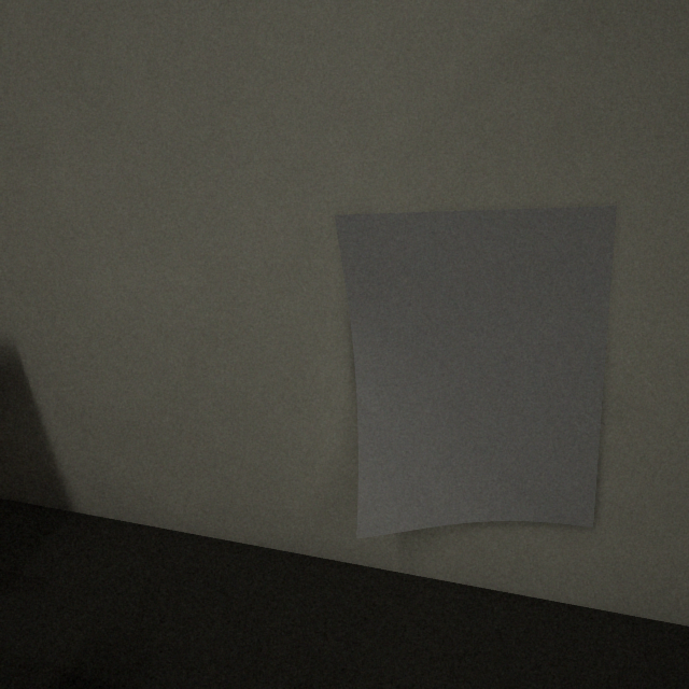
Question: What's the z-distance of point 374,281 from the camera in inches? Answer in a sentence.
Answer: Its depth is about 19.8 in.

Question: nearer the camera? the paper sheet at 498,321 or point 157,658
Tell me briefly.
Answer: Closer: the paper sheet at 498,321

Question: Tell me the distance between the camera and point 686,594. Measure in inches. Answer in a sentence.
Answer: The camera is 21.8 in from point 686,594.

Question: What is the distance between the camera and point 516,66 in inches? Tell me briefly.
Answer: Close to 15.5 in.

